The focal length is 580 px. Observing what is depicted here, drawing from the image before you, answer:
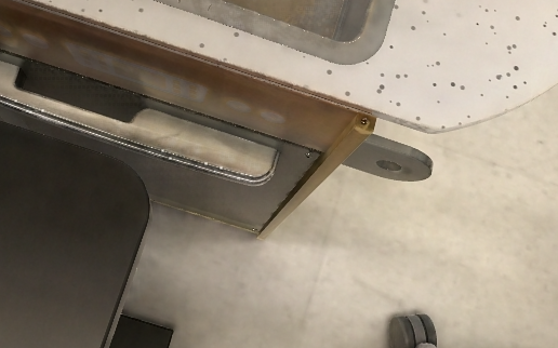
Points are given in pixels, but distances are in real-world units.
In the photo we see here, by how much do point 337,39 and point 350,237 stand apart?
52.8 cm

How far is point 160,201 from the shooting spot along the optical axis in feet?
2.772

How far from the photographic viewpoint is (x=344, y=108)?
363 mm

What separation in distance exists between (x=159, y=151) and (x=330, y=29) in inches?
6.47

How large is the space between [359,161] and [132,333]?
454mm

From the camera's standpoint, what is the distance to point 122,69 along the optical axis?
1.323 ft

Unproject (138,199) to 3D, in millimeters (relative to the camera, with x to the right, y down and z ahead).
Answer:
(-43, 8, 176)

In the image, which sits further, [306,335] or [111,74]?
[306,335]

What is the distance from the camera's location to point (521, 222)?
37.93 inches

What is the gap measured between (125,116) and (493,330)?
0.690 meters

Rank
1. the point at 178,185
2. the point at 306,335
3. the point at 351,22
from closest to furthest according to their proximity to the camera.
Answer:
the point at 351,22 → the point at 178,185 → the point at 306,335

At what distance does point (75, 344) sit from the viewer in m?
0.163

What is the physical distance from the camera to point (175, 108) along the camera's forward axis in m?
0.451

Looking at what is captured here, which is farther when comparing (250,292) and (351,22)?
(250,292)

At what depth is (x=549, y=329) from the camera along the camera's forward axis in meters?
0.925

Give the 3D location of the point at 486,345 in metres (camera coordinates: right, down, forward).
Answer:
(0.323, 0.268, 0.903)

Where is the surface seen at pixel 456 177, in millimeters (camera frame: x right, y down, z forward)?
(296, 6, 965)

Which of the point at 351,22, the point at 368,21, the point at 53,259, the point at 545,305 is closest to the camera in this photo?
the point at 53,259

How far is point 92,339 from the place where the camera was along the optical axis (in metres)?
0.164

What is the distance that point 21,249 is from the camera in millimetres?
167

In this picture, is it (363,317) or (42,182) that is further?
(363,317)

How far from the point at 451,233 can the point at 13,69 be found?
712 millimetres
